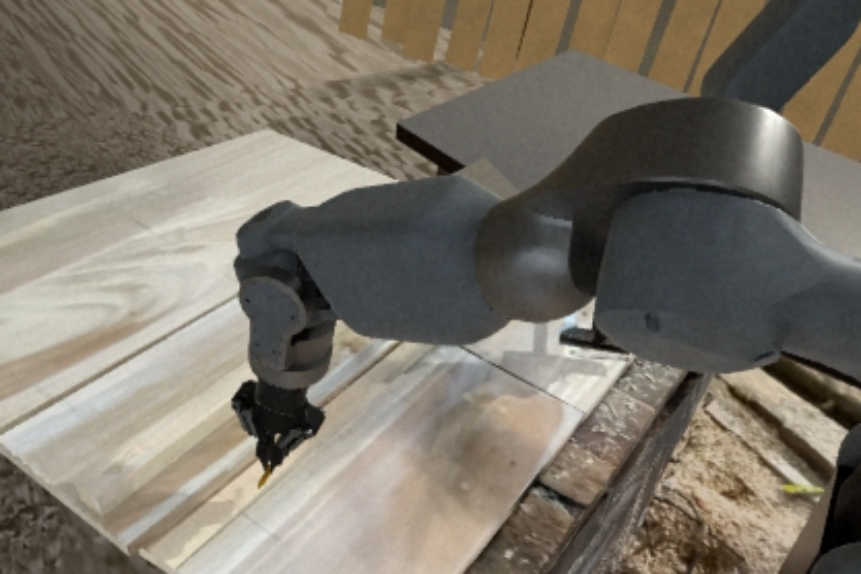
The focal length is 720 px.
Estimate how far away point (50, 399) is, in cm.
89.1
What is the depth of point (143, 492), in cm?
80.8
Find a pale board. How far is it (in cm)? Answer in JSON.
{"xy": [358, 558], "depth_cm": 80.7}
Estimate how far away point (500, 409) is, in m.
1.00
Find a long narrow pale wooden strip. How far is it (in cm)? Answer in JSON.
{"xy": [217, 409], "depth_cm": 87.2}
